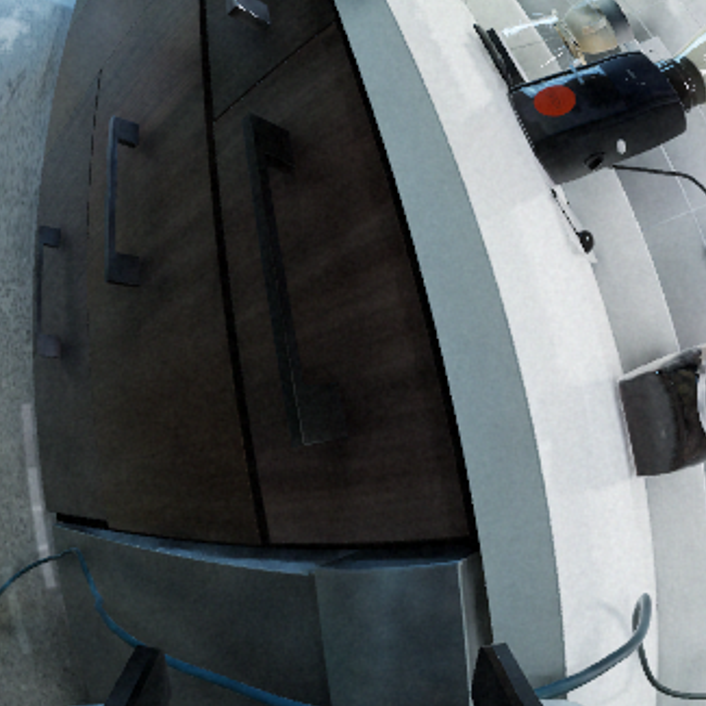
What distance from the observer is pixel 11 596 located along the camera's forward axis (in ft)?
1.982

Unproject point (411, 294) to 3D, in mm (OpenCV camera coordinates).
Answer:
(32, -32, 255)

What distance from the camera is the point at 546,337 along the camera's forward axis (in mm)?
267

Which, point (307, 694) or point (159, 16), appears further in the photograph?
point (159, 16)

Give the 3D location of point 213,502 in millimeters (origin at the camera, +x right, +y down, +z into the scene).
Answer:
(-109, 121, 351)

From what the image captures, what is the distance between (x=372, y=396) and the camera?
26.8 centimetres

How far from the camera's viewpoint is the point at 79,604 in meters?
0.551

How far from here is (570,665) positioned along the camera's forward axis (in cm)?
18.3

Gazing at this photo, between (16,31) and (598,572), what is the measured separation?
1.552m

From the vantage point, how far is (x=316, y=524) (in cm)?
28.9

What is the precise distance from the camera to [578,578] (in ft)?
0.709

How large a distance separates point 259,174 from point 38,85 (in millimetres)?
1089

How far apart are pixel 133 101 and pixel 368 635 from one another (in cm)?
63.2

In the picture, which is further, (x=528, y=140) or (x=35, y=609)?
(x=35, y=609)

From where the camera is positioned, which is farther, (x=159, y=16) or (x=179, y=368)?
(x=159, y=16)

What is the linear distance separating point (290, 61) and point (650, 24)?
2.563 feet

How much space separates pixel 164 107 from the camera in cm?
44.5
